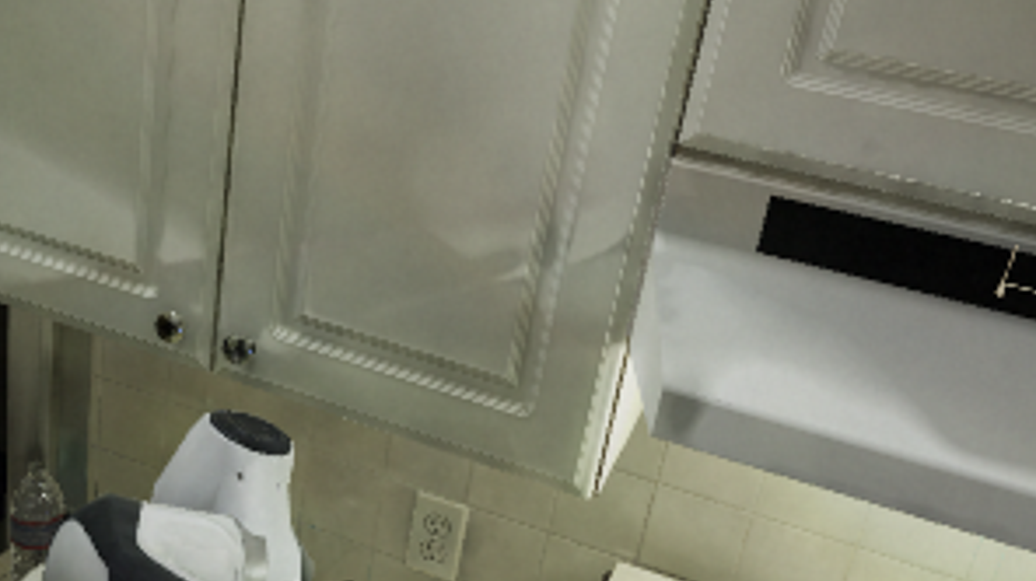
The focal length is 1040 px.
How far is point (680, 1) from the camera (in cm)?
74.8
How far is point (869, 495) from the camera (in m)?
0.640
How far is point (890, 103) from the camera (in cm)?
71.9
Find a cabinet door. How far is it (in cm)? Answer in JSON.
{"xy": [449, 222], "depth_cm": 86.2}
